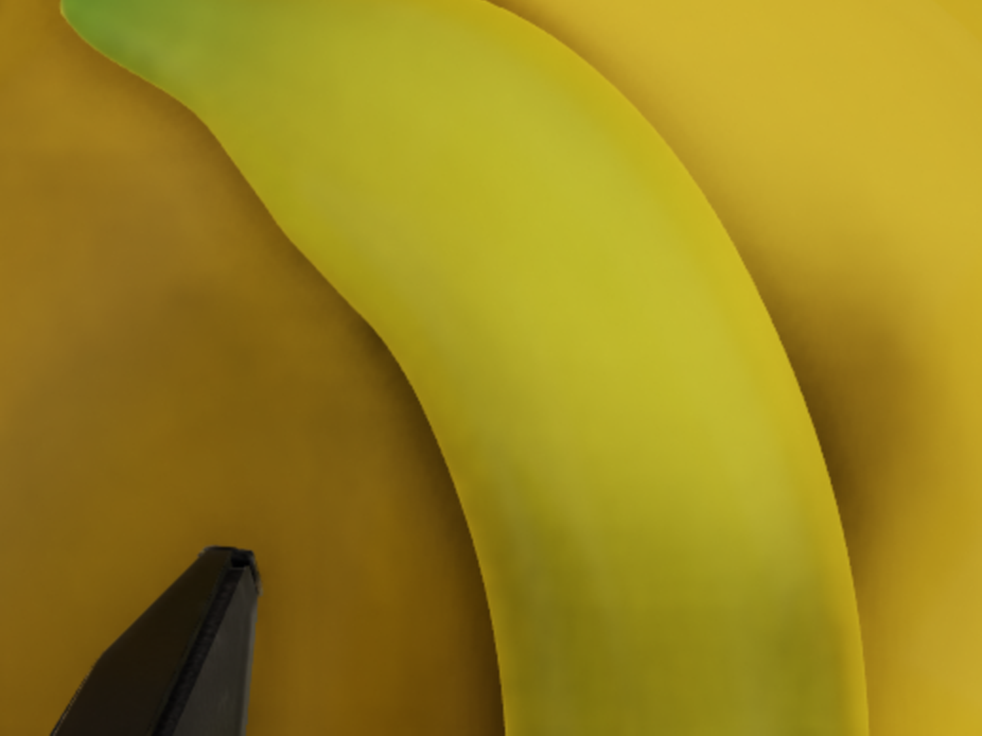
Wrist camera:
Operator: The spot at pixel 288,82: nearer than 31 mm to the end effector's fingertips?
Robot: No.
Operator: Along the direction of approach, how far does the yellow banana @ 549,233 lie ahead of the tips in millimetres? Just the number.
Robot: 25
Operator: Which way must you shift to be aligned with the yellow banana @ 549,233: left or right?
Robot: left
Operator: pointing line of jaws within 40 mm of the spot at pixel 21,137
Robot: No.
